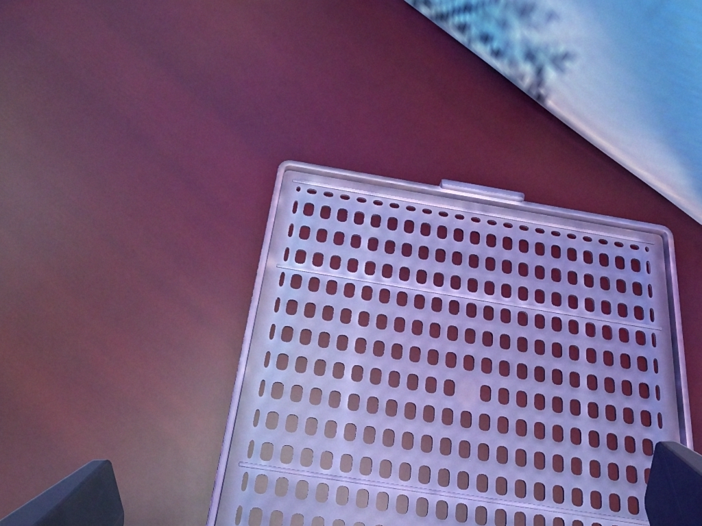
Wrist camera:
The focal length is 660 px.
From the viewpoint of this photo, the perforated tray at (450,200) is 24.3 cm away.
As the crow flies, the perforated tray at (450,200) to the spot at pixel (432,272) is 3.0 cm.
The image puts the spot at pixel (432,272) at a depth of 23.0 cm.
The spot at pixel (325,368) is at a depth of 21.1 cm.
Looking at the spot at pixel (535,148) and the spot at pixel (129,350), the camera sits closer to the spot at pixel (129,350).
